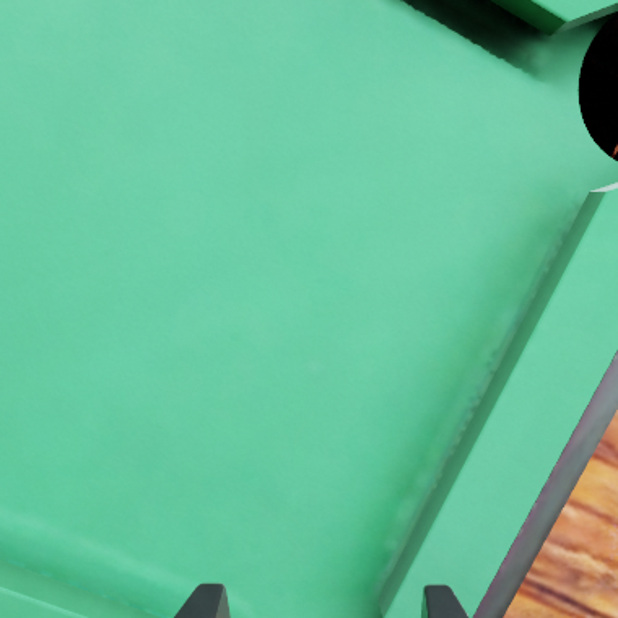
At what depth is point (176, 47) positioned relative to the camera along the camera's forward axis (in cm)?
16.5

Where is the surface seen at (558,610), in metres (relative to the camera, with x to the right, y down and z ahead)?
(0.094, 0.114, 0.245)

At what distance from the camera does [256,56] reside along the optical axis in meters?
0.165

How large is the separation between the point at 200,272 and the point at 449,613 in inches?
4.01

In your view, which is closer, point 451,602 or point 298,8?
point 451,602

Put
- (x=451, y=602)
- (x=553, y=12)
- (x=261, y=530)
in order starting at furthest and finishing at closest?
(x=261, y=530) > (x=553, y=12) > (x=451, y=602)

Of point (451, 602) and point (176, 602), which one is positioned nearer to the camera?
point (451, 602)

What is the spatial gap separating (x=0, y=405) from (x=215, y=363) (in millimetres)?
52

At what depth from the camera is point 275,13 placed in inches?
6.48

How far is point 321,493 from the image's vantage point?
0.582ft

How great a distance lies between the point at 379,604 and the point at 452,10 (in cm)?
14.9

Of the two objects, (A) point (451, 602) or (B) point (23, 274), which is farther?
(B) point (23, 274)

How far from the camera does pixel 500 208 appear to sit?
0.563ft

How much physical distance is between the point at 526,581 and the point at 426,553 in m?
0.101

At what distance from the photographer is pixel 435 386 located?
0.576 feet

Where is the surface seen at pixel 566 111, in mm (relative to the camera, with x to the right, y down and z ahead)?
(63, -48, 170)

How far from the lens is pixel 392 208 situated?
6.71 inches

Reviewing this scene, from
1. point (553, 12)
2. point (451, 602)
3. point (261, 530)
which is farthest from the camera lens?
point (261, 530)

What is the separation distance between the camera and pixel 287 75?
6.54 inches

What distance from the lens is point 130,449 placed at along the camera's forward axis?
0.174 meters

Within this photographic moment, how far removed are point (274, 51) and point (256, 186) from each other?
30 millimetres

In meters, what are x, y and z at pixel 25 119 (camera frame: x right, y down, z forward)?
(-0.063, -0.042, 0.165)

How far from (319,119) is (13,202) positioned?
0.073 meters
